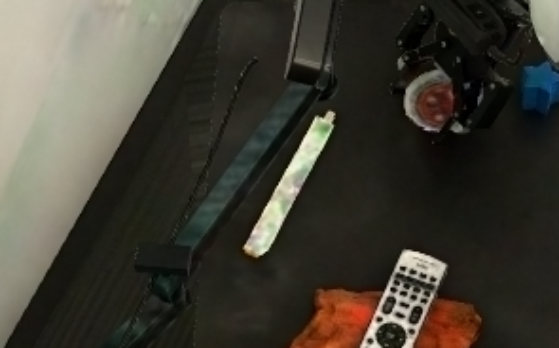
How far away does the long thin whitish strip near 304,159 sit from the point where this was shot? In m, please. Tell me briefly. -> Roughly 1.52m from the viewpoint.
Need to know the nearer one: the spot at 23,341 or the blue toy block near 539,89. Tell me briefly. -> The blue toy block near 539,89 is nearer the lens.
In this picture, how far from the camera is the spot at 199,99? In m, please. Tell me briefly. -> The spot at 199,99 sits about 2.65m away.
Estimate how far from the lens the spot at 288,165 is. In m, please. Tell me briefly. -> The spot at 288,165 sits about 1.52m away.
